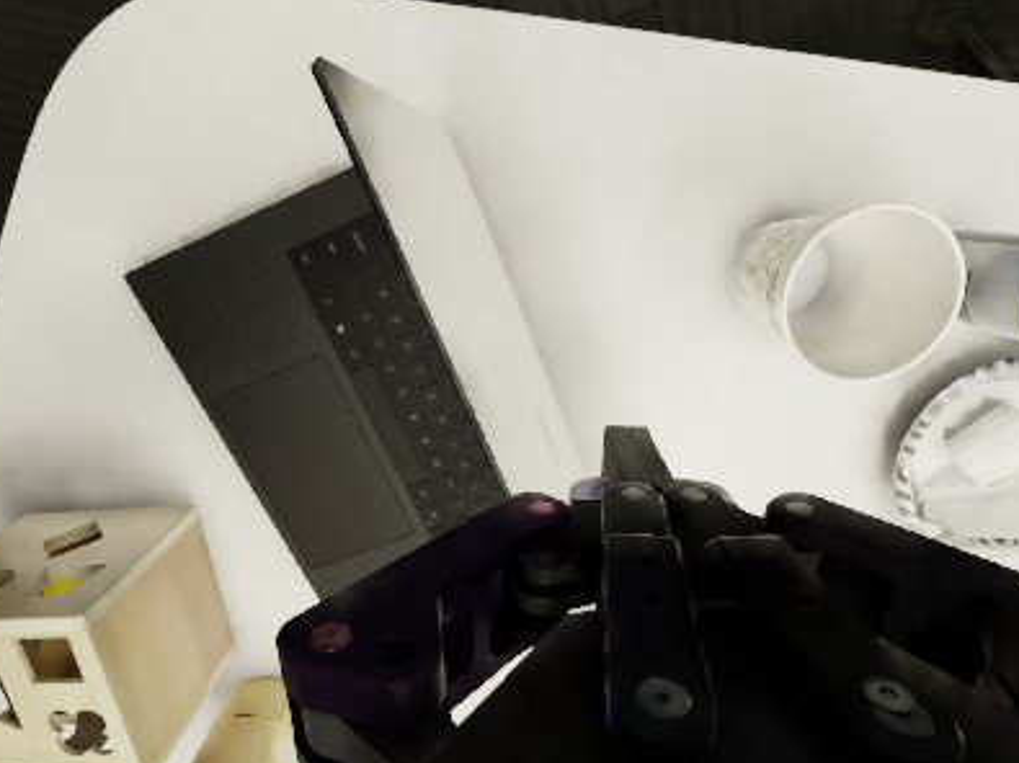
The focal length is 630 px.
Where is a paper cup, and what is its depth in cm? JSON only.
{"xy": [888, 295], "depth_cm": 35.2}
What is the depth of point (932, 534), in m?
0.44
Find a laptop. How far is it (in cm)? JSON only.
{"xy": [328, 310], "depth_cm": 41.8}
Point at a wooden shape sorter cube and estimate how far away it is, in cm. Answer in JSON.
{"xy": [148, 622], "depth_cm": 42.3}
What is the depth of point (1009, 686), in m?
0.09
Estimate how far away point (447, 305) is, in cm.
21.5
